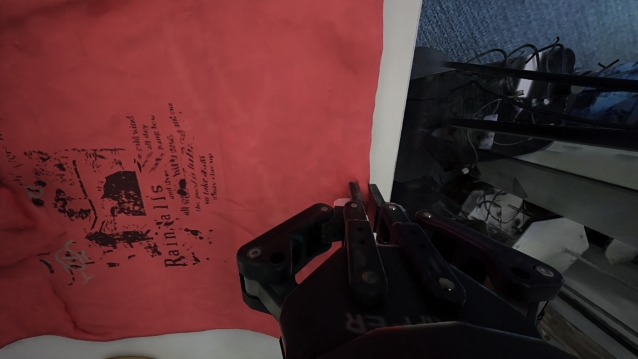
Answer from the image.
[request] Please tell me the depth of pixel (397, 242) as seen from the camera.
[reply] 99 mm
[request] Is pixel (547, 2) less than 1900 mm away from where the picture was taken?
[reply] Yes
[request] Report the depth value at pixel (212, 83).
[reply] 174 mm
